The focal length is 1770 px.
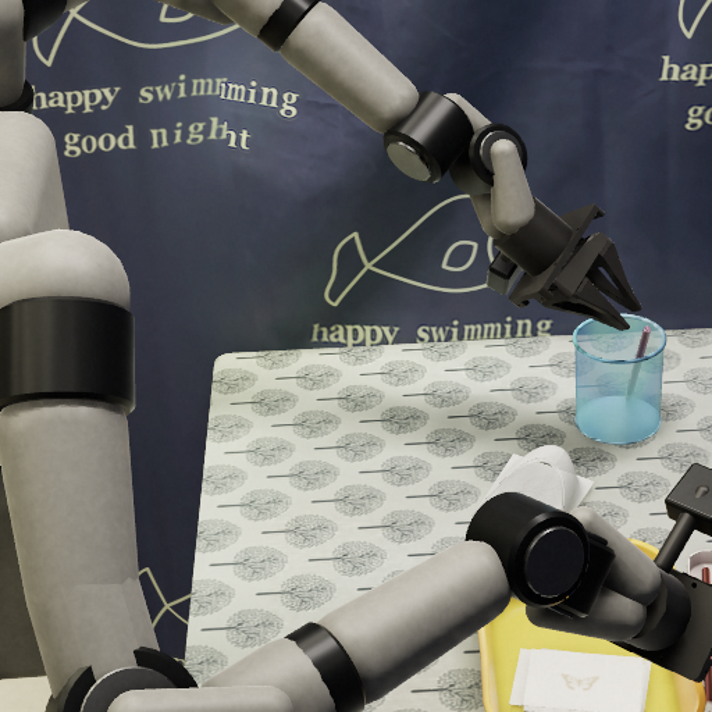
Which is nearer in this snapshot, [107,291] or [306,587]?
[107,291]

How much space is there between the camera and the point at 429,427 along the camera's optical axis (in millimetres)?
1775

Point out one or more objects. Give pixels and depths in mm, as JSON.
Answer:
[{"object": "white card", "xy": [555, 676], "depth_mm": 1433}]

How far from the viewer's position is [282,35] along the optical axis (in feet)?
5.038

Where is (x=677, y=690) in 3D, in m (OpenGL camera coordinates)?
(0.255, -0.265, -1.404)

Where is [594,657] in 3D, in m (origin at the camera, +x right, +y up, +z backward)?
(0.195, -0.246, -1.451)

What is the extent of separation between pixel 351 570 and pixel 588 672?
0.835ft

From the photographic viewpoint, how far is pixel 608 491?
166.6 centimetres

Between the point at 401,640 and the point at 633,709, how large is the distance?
0.384 meters

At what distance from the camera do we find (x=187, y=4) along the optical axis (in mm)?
1554

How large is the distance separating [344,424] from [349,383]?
0.256ft

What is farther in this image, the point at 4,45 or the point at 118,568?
the point at 4,45

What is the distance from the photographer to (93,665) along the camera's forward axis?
3.343 ft

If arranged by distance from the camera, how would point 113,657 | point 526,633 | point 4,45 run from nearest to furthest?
point 113,657, point 4,45, point 526,633

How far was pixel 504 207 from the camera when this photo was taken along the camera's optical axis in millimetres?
1564

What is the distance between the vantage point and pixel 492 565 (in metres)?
1.114

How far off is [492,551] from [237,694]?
198 mm

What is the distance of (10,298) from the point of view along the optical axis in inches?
41.87
